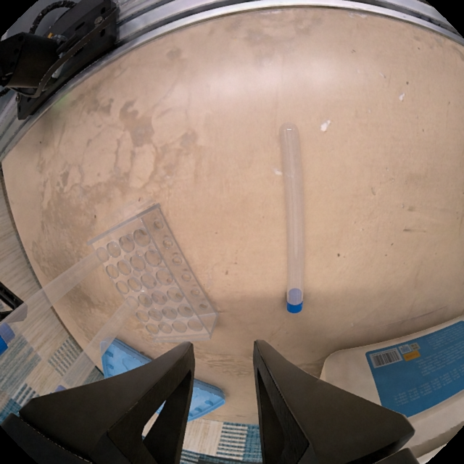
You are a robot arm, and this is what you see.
With the gripper as reference, the surface at 210,27 sits to the left.
With the gripper as reference, the clear test tube rack at 188,330 sits to the left.
With the gripper as reference, the test tube at 295,202 sits to the right.
With the gripper as reference, the surface at 380,143 sits to the right.
